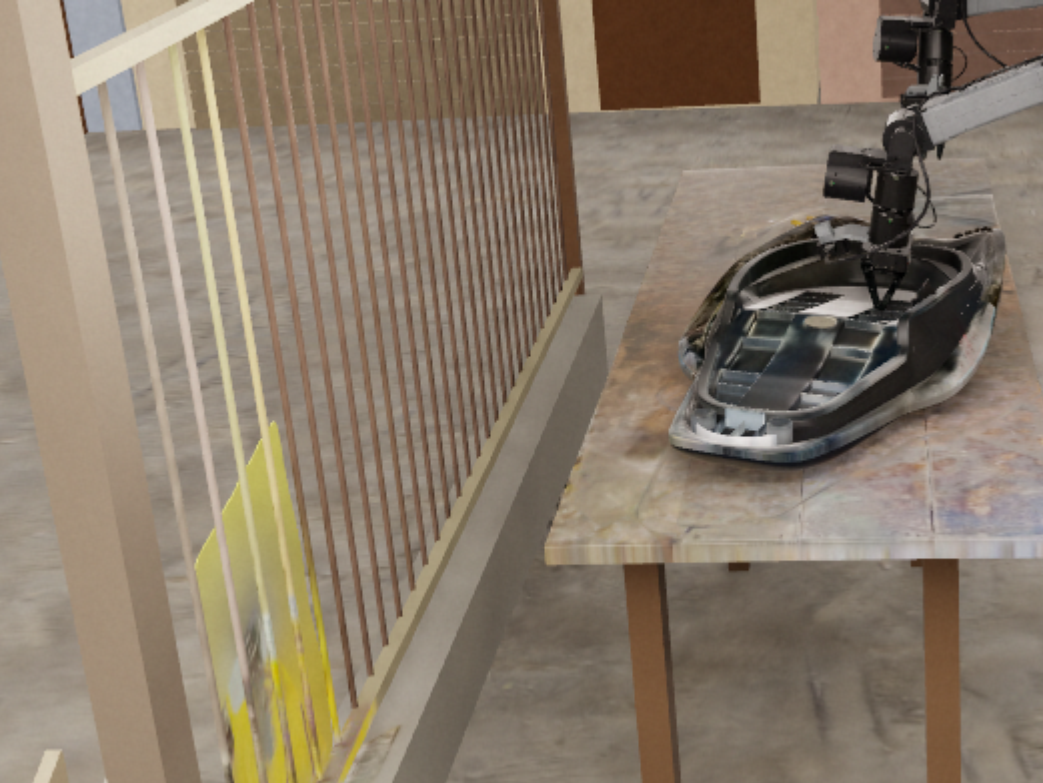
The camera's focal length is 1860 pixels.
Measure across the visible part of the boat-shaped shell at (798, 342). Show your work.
Real span ≈ 43.9 cm
Edges: (683, 332), (982, 359)
Span in pixels = √((982 − 683)² + (359 − 332)²) = 300 px
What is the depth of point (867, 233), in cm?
262.0
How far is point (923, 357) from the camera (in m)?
2.513
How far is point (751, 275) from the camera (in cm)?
271.7
